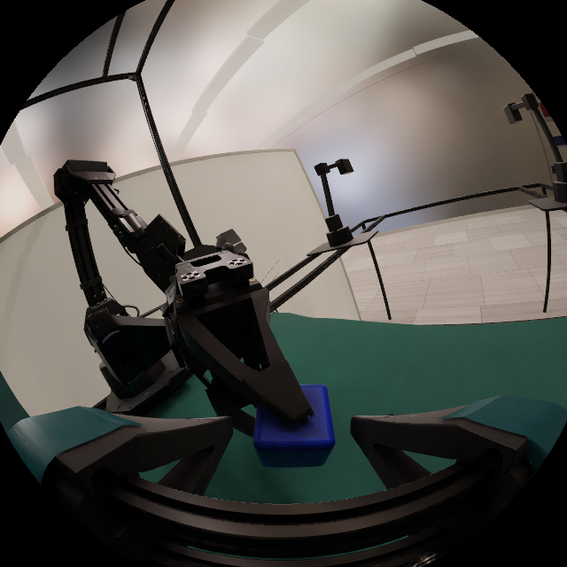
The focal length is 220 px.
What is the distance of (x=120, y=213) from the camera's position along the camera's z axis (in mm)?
226

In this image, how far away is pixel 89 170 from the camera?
0.737ft

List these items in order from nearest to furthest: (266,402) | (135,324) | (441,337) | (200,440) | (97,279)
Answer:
(200,440), (266,402), (135,324), (441,337), (97,279)

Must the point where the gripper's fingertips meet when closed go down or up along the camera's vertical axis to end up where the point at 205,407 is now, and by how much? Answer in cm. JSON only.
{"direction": "down", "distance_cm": 11.5}

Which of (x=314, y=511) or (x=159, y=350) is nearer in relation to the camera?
(x=314, y=511)

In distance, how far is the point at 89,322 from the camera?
12.4 centimetres

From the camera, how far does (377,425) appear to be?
71 millimetres

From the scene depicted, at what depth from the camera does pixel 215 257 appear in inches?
5.70

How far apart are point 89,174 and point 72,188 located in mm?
34

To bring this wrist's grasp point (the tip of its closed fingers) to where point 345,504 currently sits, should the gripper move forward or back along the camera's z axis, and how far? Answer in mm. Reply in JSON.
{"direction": "back", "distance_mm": 73}

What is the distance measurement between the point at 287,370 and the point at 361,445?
0.181 ft

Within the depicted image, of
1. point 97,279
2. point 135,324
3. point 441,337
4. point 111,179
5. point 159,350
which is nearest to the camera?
point 135,324

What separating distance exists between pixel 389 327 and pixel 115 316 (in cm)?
33.9

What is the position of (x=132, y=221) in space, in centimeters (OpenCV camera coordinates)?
(-20.2, -8.4, 23.4)

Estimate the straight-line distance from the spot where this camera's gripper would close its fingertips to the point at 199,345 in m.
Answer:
0.064

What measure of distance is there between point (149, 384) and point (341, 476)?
35.1 centimetres

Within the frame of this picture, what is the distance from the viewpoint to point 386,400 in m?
0.181

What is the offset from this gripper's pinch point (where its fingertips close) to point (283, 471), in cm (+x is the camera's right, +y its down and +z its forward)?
(-0.4, 10.0, 4.9)

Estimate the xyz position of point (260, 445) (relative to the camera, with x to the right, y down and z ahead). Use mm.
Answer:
(-11, 74, 80)

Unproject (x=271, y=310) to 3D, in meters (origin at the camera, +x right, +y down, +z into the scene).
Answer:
(-0.030, 0.069, 0.549)

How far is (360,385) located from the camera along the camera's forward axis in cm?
21.7

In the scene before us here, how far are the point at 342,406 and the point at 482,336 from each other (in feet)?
0.612

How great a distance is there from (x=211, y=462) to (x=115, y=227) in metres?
0.289

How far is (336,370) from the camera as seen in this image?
0.259 m

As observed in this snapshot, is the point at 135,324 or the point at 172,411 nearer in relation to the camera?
the point at 135,324

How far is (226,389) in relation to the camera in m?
0.158

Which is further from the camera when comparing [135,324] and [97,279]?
[97,279]
